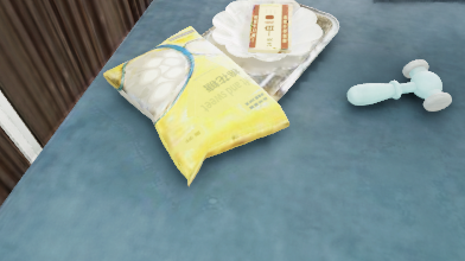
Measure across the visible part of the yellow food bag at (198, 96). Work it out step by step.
Actual size ≈ 14.9 cm
Edges: (156, 130), (238, 66)
Apparent size = sqrt((238 - 156)^2 + (130 - 66)^2) = 104 px
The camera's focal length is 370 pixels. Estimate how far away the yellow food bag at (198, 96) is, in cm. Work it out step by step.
Depth = focal length * actual size / apparent size = 370 * 14.9 / 104 = 53.0 cm
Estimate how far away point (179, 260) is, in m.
0.42
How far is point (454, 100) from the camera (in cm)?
51.7
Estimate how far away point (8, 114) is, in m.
0.82
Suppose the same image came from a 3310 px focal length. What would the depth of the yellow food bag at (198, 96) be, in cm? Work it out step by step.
Depth = focal length * actual size / apparent size = 3310 * 14.9 / 104 = 474.2 cm
